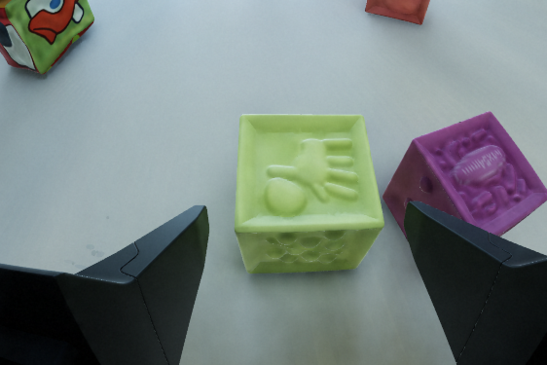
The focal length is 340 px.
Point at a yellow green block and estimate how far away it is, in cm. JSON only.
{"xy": [315, 200], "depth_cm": 12.5}
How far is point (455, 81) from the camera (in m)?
0.237
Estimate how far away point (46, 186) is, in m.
0.178
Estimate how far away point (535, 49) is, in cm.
27.9
